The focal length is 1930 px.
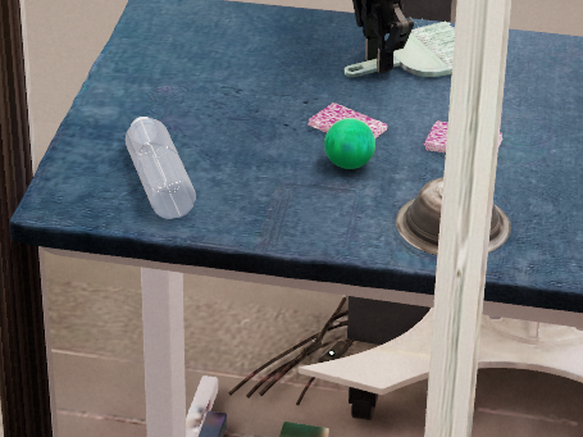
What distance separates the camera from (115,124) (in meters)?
2.519

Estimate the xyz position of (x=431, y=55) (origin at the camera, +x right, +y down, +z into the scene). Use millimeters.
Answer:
(192, -223, 2653)

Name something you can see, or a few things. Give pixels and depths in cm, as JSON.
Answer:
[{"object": "clear plastic bottle", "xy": [153, 169], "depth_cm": 234.3}, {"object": "green ball", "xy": [353, 146], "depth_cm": 239.9}]

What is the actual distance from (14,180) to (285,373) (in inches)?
37.98

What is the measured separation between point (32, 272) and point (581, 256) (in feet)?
2.344

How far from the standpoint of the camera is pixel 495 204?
2382 millimetres

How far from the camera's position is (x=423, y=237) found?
7.573 ft

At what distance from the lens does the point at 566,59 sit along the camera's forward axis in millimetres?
2672

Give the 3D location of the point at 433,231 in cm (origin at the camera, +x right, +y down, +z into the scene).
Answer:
(16.9, 1.5, 229.9)

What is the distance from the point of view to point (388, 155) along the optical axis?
246.8cm

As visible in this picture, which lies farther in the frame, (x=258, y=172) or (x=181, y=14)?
(x=181, y=14)

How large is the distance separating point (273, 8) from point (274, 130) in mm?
326

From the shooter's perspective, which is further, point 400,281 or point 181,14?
point 181,14

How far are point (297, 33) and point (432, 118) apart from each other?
282 millimetres

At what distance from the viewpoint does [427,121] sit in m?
2.537

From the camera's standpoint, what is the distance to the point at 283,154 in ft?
8.094

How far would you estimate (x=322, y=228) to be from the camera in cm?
233.4

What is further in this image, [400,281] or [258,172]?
[258,172]
